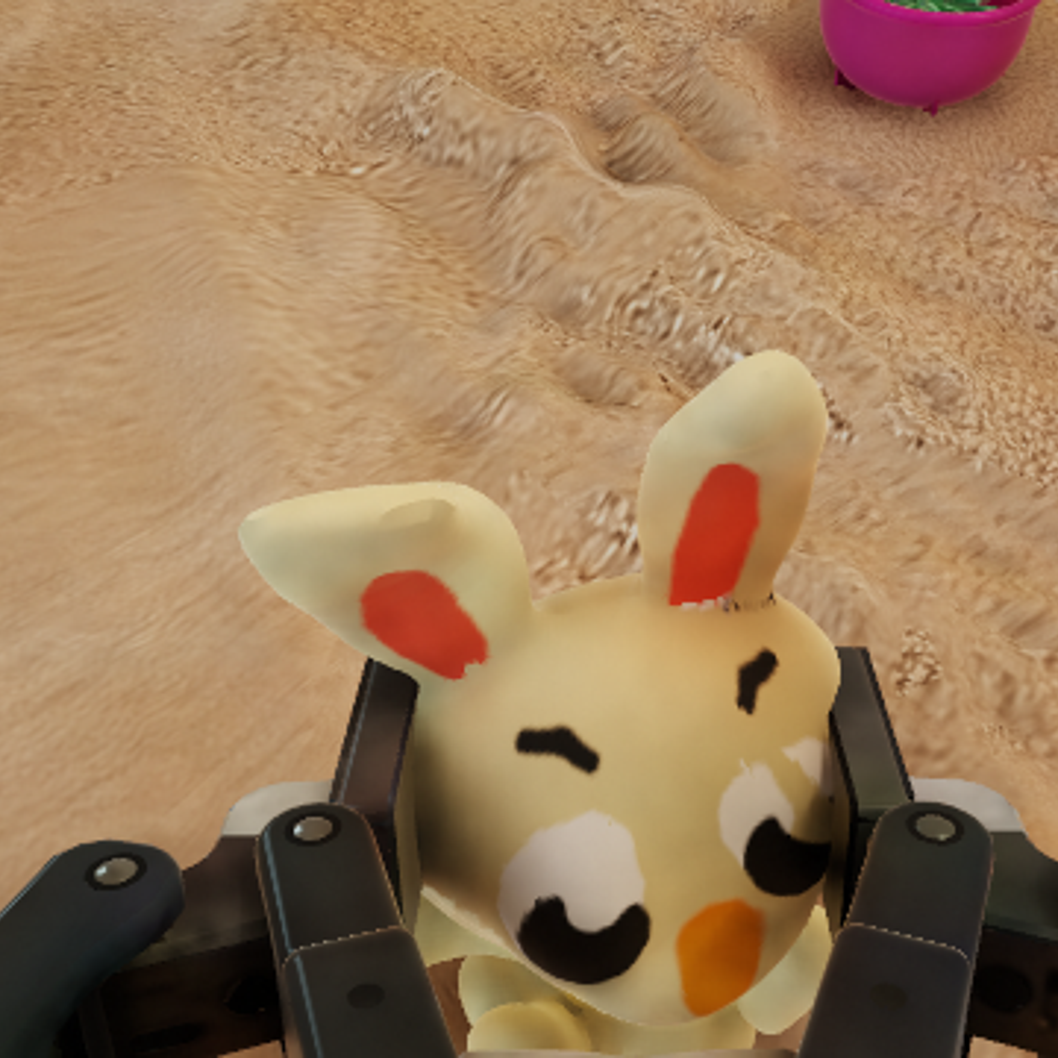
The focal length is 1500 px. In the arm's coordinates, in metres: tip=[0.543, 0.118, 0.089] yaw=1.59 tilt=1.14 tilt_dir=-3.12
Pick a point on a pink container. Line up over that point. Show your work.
Pink container: pixel (941, 74)
Spot straight below the gripper: (619, 917)
Gap right in the image: about 0.083 m
Gap up in the image: about 0.220 m
Image right, in the arm's axes = (cos(yaw), sin(yaw)) = (cos(1.59), sin(1.59)) = (-0.019, 1.000)
Image up, in the arm's axes = (-sin(yaw), cos(yaw)) = (-1.000, -0.019)
Move = gap right * image right + gap up * image up = 0.083 * (-0.019, 1.000) + 0.220 * (-1.000, -0.019) = (-0.222, 0.079) m
Goal = tip + move = (0.543, 0.118) + (-0.222, 0.079) = (0.321, 0.197) m
Length of the move = sqrt((-0.222)^2 + 0.079^2) = 0.236 m
Lined up to begin with (within 0.02 m)? 0.236 >= 0.02, so no
